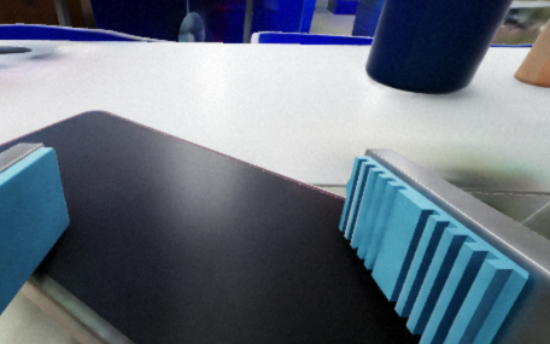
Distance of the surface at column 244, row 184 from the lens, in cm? Approximately 10.7 centimetres.
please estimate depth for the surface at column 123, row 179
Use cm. The surface at column 123, row 179 sits about 10.0 centimetres away.
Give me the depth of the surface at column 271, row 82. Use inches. 9.7 inches or so.
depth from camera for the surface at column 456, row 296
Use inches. Depth: 2.1 inches.
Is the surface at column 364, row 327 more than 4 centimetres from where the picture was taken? Yes
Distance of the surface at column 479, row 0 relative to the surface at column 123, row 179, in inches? That's roughly 8.5 inches.
